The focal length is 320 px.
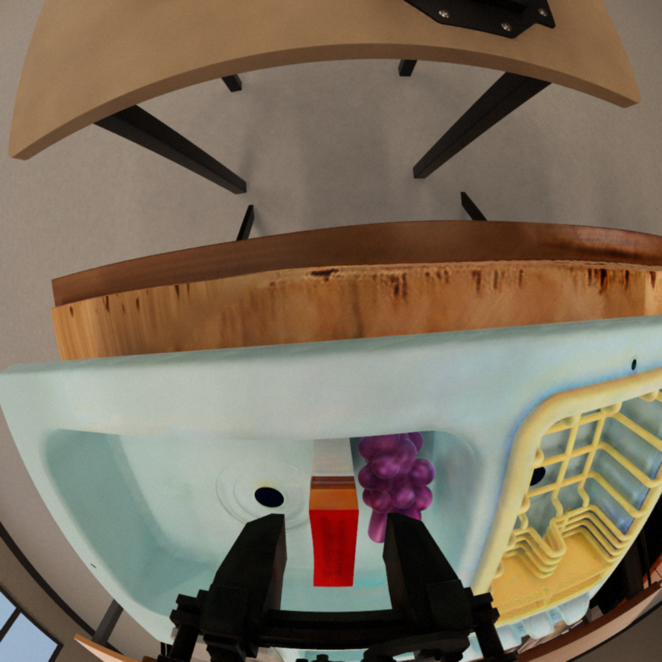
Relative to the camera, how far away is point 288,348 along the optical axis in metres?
0.098

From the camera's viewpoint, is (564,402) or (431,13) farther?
(431,13)

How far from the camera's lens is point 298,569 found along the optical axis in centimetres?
19.1

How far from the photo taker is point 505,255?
0.174m

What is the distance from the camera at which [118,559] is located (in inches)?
5.67

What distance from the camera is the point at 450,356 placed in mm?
90

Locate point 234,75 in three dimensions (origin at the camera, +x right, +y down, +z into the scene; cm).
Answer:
(-27.5, -72.7, 69.0)

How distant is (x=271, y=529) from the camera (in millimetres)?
97

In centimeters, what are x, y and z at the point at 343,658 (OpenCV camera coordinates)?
(1.0, 24.9, 15.5)

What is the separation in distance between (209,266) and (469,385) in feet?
0.505

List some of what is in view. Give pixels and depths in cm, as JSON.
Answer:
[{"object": "yellow dish rack", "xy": [565, 565], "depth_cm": 13.7}]

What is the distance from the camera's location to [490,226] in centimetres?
17.0

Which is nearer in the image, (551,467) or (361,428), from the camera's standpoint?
(361,428)

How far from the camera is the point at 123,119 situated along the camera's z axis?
0.914ft

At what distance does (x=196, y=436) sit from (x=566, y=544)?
0.825 feet

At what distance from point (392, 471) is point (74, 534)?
0.190 metres

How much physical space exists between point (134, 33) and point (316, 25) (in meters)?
0.148
